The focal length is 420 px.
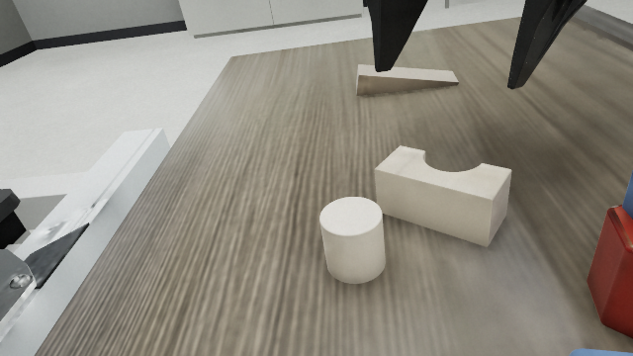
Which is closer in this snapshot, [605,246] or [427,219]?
[605,246]

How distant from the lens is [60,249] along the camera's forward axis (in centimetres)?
26.2

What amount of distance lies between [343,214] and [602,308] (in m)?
0.107

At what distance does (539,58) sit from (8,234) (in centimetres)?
33.2

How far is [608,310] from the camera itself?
0.157 m

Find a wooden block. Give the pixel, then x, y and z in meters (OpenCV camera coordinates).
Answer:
(444, 200), at (0.062, 0.011, 0.205)

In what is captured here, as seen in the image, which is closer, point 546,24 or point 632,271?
point 632,271

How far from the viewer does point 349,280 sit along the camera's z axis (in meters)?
0.196

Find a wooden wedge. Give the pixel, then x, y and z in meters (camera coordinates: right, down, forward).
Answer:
[405, 81], at (0.079, -0.086, 0.374)

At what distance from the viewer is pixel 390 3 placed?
0.236 metres

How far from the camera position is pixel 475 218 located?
19.9 cm

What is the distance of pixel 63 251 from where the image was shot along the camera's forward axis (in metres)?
0.260

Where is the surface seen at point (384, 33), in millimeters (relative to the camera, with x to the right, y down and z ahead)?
(38, -82, 238)

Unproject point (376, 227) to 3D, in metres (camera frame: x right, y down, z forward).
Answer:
(0.026, 0.022, 0.184)

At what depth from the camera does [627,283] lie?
147 mm

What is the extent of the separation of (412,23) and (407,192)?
0.108 meters

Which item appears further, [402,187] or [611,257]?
[402,187]

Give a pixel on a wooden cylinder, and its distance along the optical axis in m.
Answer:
(348, 220), 0.189 m

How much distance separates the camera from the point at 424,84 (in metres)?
0.374

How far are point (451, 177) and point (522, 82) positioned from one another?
0.178ft
